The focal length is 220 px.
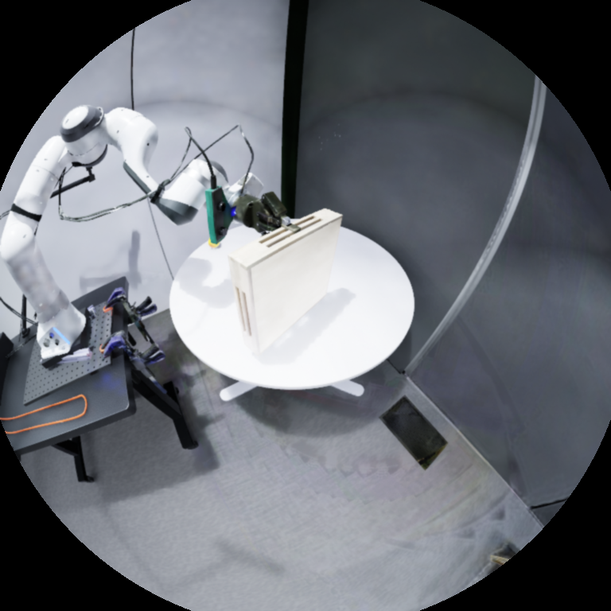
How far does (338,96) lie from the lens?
89.1 centimetres

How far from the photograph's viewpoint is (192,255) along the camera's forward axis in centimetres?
94.3

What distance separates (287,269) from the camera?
1.477ft

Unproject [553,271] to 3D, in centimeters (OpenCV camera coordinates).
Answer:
(89.6, -12.2, 44.6)

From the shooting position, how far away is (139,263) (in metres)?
1.285

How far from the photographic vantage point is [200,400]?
1.184 meters

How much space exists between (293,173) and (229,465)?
2.027m

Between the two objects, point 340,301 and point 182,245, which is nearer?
point 340,301

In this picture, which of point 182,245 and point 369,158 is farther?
point 182,245

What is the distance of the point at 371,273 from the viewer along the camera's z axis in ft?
2.983

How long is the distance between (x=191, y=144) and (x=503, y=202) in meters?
1.626

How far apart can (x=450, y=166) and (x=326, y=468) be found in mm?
1535

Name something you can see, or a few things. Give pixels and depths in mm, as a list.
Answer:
- wooden crate (271, 310): 486 mm

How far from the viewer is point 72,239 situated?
0.836m

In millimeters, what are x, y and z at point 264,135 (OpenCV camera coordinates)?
(-284, -1176, 1229)

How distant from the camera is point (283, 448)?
1.042 meters

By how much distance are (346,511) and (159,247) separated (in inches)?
78.34

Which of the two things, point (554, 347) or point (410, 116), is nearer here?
point (554, 347)
